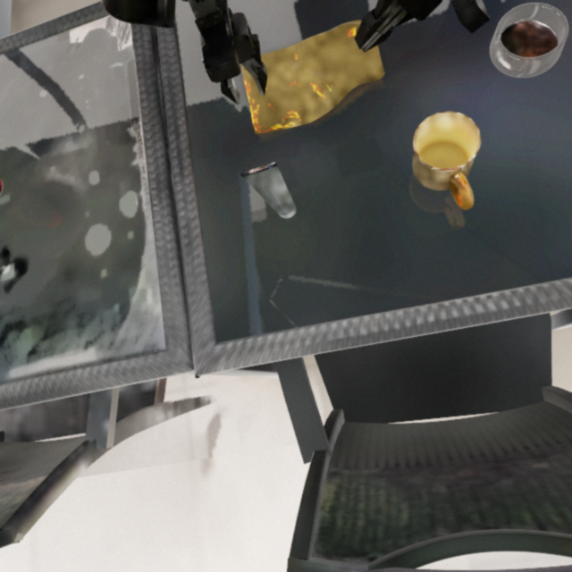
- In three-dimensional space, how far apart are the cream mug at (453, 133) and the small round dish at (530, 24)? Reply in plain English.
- approx 22.8 centimeters
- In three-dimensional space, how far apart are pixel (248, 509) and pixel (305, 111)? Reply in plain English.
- approx 116.0 centimeters
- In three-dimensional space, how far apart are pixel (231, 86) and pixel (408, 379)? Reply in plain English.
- approx 68.8 centimeters
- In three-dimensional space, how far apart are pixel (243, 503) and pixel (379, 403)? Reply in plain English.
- approx 66.3 centimeters
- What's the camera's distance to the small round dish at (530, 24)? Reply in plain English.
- Somewhere near 73.8 centimeters.
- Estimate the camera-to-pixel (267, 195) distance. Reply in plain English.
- 69.4 centimeters from the camera.
